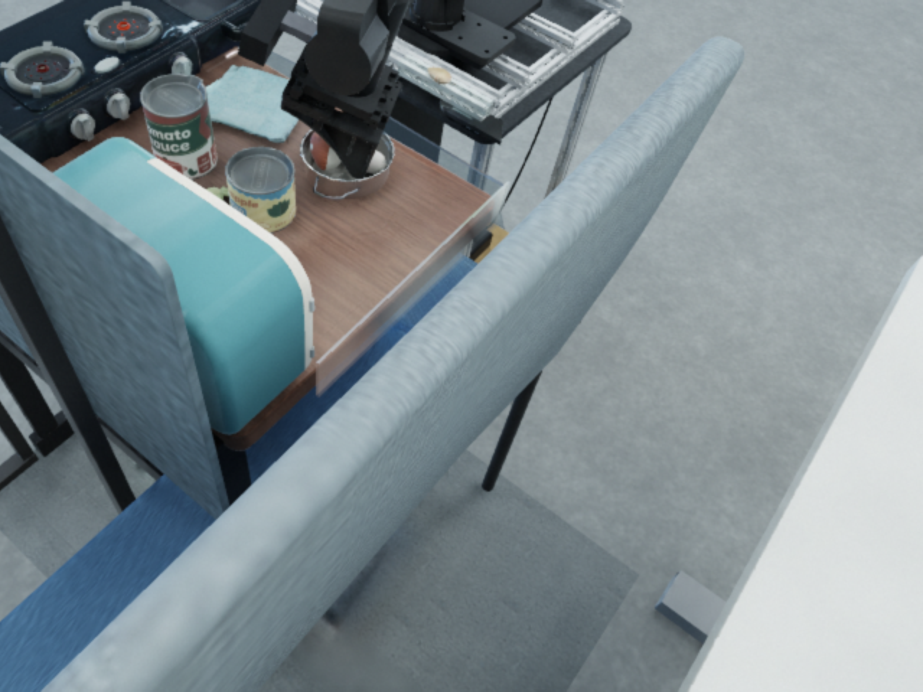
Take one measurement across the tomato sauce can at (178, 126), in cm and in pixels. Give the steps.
Physical size ≈ 6.4 cm
Edge pixels: (148, 134), (210, 119)
Size in pixels = √((210 - 148)² + (134 - 119)²) = 64 px
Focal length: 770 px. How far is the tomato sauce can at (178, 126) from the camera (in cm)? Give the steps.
Depth = focal length × physical size / size in pixels = 770 × 6.4 / 64 = 77.0 cm
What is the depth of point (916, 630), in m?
0.55
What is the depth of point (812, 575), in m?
0.57
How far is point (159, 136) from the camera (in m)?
0.77
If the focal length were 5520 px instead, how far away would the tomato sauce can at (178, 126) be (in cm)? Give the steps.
Depth = focal length × physical size / size in pixels = 5520 × 6.4 / 64 = 552.0 cm
